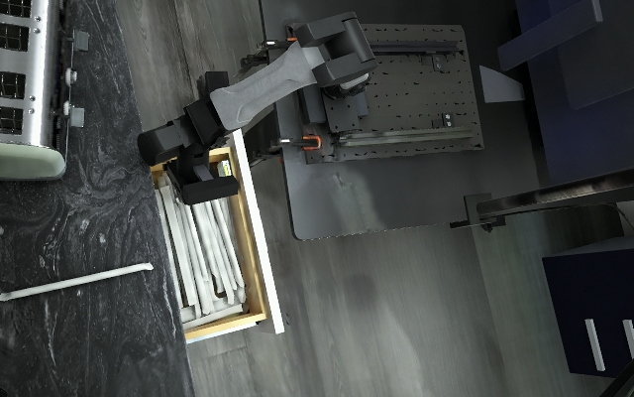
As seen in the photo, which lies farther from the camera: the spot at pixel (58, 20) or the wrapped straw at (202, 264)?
The wrapped straw at (202, 264).
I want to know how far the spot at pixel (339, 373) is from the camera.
2.17 m.
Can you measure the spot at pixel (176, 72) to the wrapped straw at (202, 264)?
1.01 m.
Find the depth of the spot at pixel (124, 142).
1.15 m.
